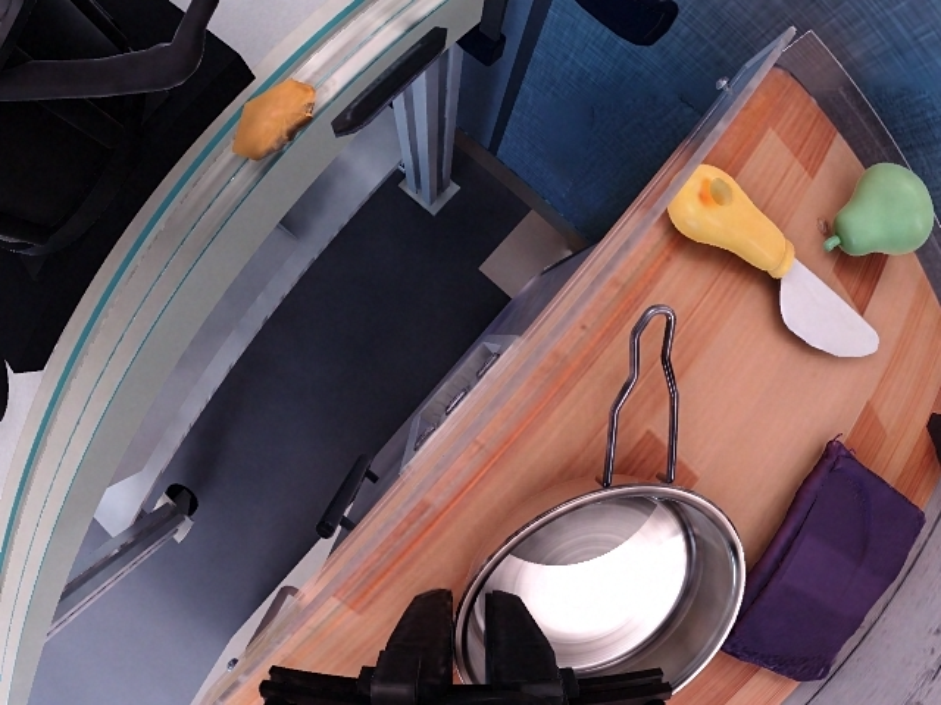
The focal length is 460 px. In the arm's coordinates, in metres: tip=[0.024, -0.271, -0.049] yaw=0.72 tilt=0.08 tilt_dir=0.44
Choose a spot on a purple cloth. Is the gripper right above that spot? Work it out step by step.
Purple cloth: at (793, 617)
Going straight down, the gripper lands at: (467, 599)
Offset right in the image: about 0.142 m
Offset up in the image: about -0.033 m
Image right, in the arm's axes = (cos(yaw), sin(yaw)) = (cos(0.72), sin(0.72)) = (0.752, 0.659)
Image up, in the arm's axes = (-sin(yaw), cos(yaw)) = (-0.659, 0.752)
Move = offset right * image right + offset up * image up = 0.142 * (0.752, 0.659) + (-0.033) * (-0.659, 0.752) = (0.129, 0.069) m
Goal = tip + move = (0.024, -0.271) + (0.129, 0.069) = (0.153, -0.202) m
Length of the move = sqrt(0.129^2 + 0.069^2) = 0.146 m
Lined up (within 0.02 m)? 0.146 >= 0.02, so no
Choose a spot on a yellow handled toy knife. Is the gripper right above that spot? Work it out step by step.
Yellow handled toy knife: at (818, 317)
Going straight down, the gripper lands at: (467, 599)
Offset right in the image: about 0.138 m
Offset up in the image: about 0.097 m
Image right, in the arm's axes = (cos(yaw), sin(yaw)) = (cos(0.72), sin(0.72)) = (0.752, 0.659)
Image up, in the arm's axes = (-sin(yaw), cos(yaw)) = (-0.659, 0.752)
Move = offset right * image right + offset up * image up = 0.138 * (0.752, 0.659) + 0.097 * (-0.659, 0.752) = (0.040, 0.164) m
Goal = tip + move = (0.024, -0.271) + (0.040, 0.164) = (0.064, -0.107) m
Length of the move = sqrt(0.040^2 + 0.164^2) = 0.169 m
Lined up (within 0.02 m)? 0.169 >= 0.02, so no
